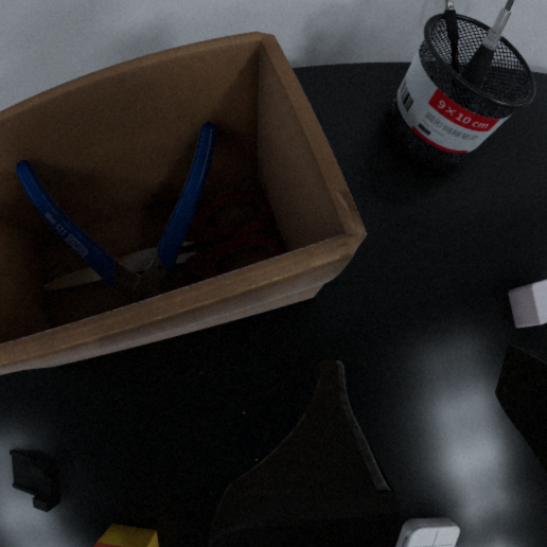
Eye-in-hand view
Prompt: what's the gap in depth from the white rounded case seen at (431,545) to point (498,230)
Use cm. No need to be exact. Say it as you would aloud.
Response: Seven centimetres

Prompt: How much more distant from the viewpoint is the black mesh pen holder seen at (418,117) than the blue handled cutting pliers seen at (62,225) in cm? No need to be exact. Say it as you would aloud.
Response: Six centimetres

Prompt: Who's farther from the camera here, the white block seen at (534,301) or the yellow block seen at (118,534)?
Response: The white block

Prompt: What's the distance to the red handled scissors seen at (249,239) from the camera position in cm? No need to be exact. Say it as you would aloud.
Response: Twenty-three centimetres

Prompt: Determine the distance from the white rounded case seen at (431,545) to the white block seen at (534,301). Use cm. No need to be exact. Say it as you would aloud.
Response: Twenty centimetres

